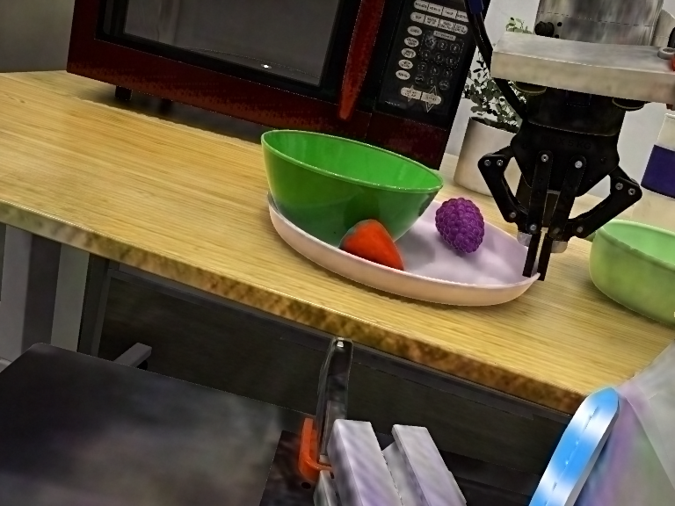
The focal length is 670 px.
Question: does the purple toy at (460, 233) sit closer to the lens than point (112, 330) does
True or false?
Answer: True.

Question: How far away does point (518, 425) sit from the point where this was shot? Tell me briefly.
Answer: About 200 cm.

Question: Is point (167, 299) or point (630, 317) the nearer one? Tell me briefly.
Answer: I'd say point (630, 317).

